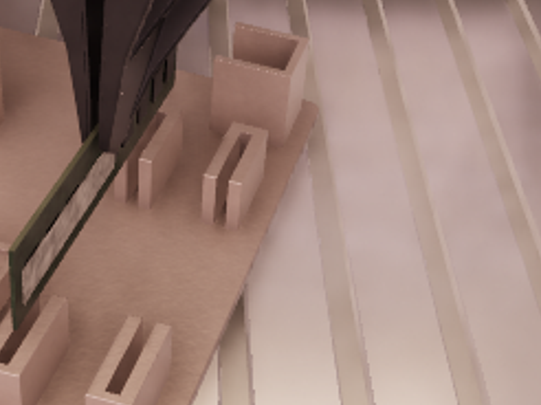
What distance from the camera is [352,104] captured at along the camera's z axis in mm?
500

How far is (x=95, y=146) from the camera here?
0.351m

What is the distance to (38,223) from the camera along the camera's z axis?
0.319m

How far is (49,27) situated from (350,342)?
0.236 metres

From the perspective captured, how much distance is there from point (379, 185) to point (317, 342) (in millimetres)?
92

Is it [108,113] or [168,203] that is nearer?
[108,113]

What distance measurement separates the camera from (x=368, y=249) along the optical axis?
0.427 metres

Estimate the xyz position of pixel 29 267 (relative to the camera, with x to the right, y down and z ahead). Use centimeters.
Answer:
(-6.8, 1.8, 31.8)

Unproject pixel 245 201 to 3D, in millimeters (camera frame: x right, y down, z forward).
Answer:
(-9, 0, 421)

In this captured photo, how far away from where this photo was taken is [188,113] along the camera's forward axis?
18.68 inches

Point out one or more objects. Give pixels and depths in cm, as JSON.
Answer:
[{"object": "green memory module", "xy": [80, 199], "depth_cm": 34.6}]

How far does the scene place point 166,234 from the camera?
41.6 centimetres

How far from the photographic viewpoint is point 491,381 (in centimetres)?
38.2

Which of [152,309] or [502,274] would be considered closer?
[152,309]

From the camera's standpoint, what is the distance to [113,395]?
0.328 meters

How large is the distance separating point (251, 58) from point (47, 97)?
88 mm
